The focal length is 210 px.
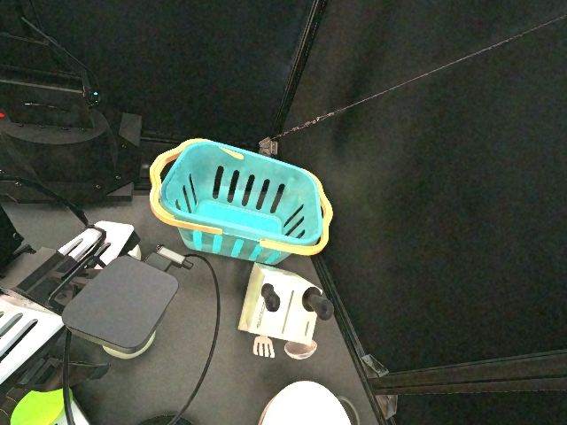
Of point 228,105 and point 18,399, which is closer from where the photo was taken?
point 18,399

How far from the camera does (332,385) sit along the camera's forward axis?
1.055 feet

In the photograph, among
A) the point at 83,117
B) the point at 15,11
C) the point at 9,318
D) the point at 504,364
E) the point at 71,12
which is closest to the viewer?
the point at 9,318

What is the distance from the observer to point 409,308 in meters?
0.29

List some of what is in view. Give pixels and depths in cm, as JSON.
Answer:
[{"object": "toy knife block", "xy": [294, 328], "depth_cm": 25.0}, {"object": "teal basket", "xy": [233, 229], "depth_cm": 28.3}, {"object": "black-handled utensil", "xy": [311, 294], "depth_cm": 25.3}, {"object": "toy fork", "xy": [266, 341], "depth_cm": 26.0}]

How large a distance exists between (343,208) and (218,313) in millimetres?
302

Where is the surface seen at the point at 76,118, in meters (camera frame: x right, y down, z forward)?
(-0.315, -0.144, 0.325)

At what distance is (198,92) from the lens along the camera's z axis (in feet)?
1.60

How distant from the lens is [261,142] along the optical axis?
63.8cm

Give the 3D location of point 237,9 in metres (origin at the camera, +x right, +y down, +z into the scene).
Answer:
(-0.085, -0.379, 0.397)

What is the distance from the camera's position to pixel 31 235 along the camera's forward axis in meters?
0.32

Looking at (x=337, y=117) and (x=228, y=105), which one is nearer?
(x=337, y=117)

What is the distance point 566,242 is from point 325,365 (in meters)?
0.32

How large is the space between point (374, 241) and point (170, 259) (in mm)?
288

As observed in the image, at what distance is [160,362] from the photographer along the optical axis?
27.4cm

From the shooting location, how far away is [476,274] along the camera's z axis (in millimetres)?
221

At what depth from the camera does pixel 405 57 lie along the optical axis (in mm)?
282

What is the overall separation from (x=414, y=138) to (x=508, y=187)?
0.11 metres
